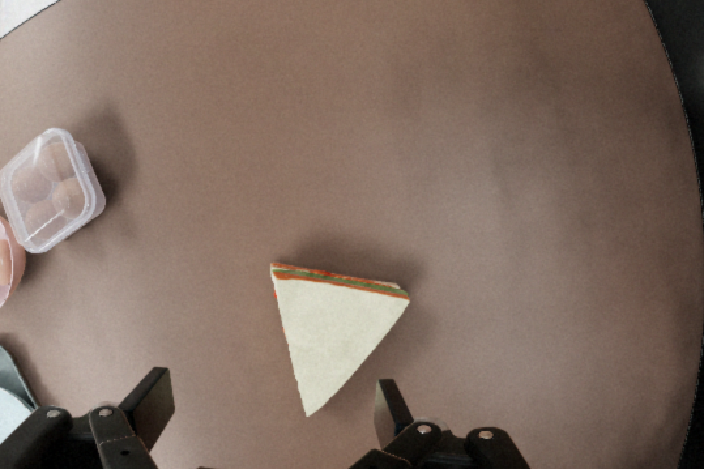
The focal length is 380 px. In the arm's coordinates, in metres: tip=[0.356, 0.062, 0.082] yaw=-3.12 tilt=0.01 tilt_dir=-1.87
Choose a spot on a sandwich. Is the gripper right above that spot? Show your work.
Sandwich: at (333, 316)
Spot straight below the gripper: (288, 308)
Error right in the image ≈ 0.037 m
Error up in the image ≈ -0.007 m
Image right, in the arm's axes = (cos(yaw), sin(yaw)) = (cos(-3.12), sin(-3.12)) = (-1.000, -0.022)
Image up, in the arm's axes = (-sin(yaw), cos(yaw)) = (0.022, -1.000)
Move = error right × image right + error up × image up = 0.037 × (-1.000, -0.022) + (-0.007) × (0.022, -1.000) = (-0.037, 0.006) m
New position = tip + move = (0.356, 0.062) + (-0.037, 0.006) = (0.319, 0.068) m
Distance to move = √((-0.037)² + 0.006²) = 0.037 m
Lined up (within 0.02 m)? 0.037 ≥ 0.02, so no
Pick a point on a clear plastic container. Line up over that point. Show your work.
Clear plastic container: at (35, 214)
Spot straight below the gripper: (288, 308)
Error right in the image ≈ -0.232 m
Error up in the image ≈ 0.078 m
Image right, in the arm's axes = (cos(yaw), sin(yaw)) = (cos(-3.12), sin(-3.12)) = (-1.000, -0.022)
Image up, in the arm's axes = (-sin(yaw), cos(yaw)) = (0.022, -1.000)
Move = error right × image right + error up × image up = -0.232 × (-1.000, -0.022) + 0.078 × (0.022, -1.000) = (0.234, -0.073) m
New position = tip + move = (0.356, 0.062) + (0.234, -0.073) = (0.590, -0.011) m
Distance to move = √(0.234² + (-0.073)²) = 0.245 m
Lined up before the move (within 0.02 m)? 0.245 ≥ 0.02, so no
